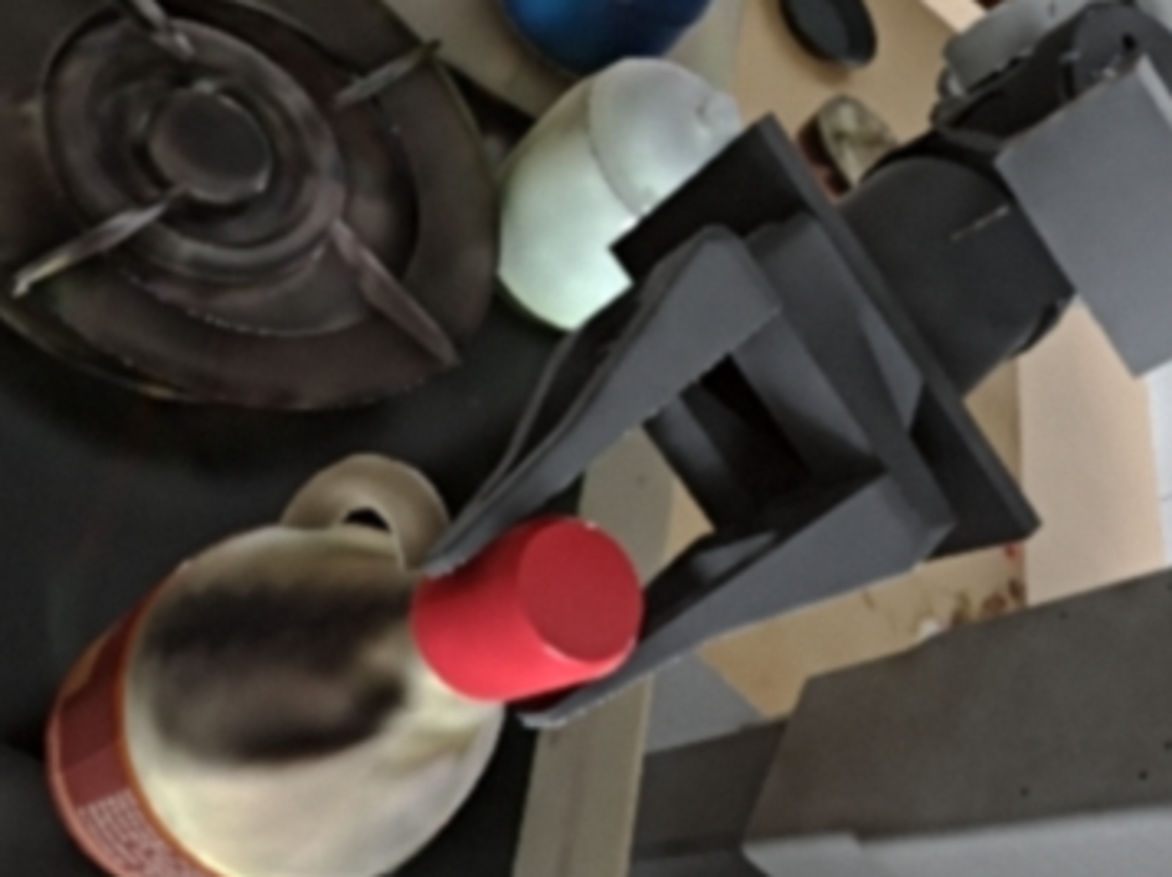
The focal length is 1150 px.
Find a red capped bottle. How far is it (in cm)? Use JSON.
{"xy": [230, 767], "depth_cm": 24.0}
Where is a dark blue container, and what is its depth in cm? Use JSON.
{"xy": [535, 8], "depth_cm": 68.7}
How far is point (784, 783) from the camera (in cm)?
85.4
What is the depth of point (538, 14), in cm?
68.9
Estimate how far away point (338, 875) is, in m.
0.266
